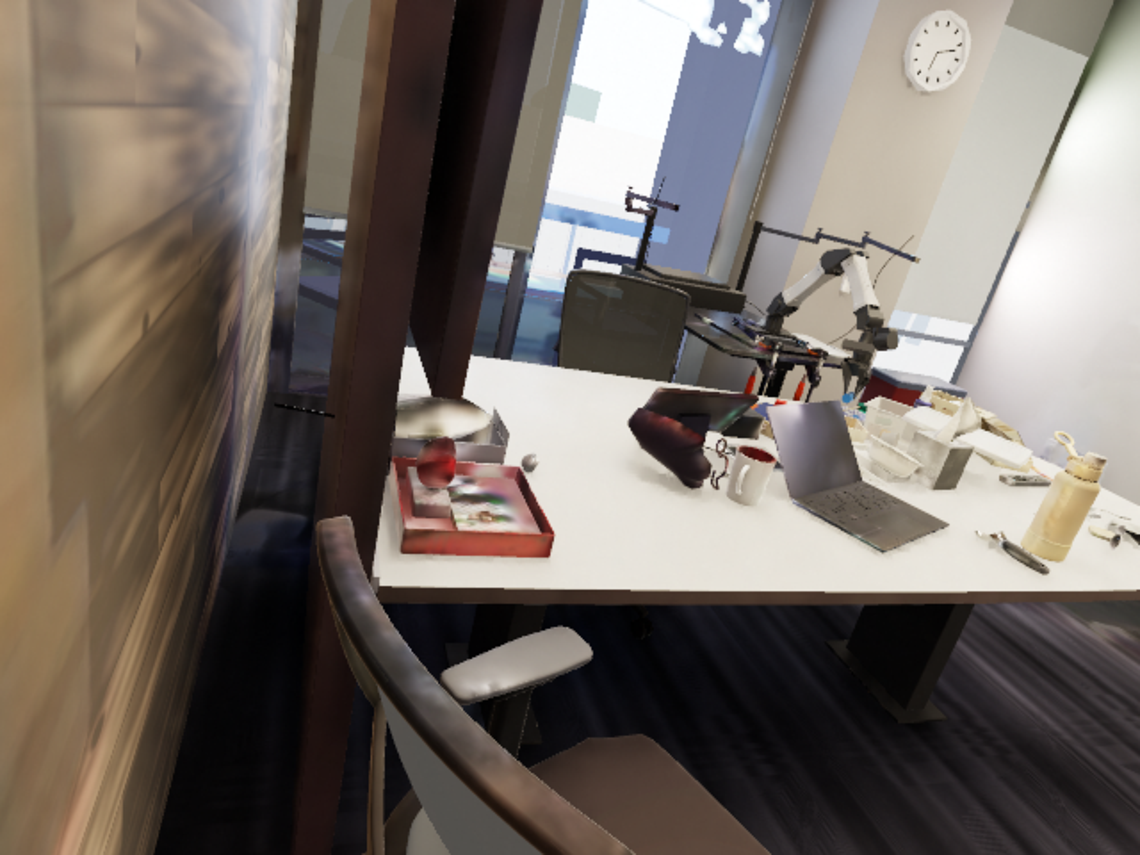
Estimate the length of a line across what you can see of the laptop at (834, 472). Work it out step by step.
Physical span ≈ 40.5 cm
Edges: (775, 406), (899, 546)
Span in the image = √((899 − 775)² + (546 − 406)²) = 187 px
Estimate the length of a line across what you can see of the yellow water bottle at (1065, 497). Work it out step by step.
Physical span ≈ 24.5 cm
Edges: (1047, 558), (1079, 456)
Span in the image = √((1079 − 1047)² + (558 − 456)²) = 107 px
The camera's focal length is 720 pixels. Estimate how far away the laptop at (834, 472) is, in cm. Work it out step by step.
Distance from the camera = focal length × physical span ÷ span in the image = 720 × 40.5 ÷ 187 = 155.9 cm
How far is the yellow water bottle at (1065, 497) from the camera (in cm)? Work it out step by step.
Distance from the camera = focal length × physical span ÷ span in the image = 720 × 24.5 ÷ 107 = 164.9 cm
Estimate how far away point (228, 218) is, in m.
1.503
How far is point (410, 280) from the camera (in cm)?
89.3
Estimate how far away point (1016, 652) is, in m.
2.757
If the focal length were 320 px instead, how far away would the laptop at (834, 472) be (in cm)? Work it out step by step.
Distance from the camera = focal length × physical span ÷ span in the image = 320 × 40.5 ÷ 187 = 69.3 cm
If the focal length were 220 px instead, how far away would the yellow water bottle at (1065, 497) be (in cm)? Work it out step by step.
Distance from the camera = focal length × physical span ÷ span in the image = 220 × 24.5 ÷ 107 = 50.4 cm
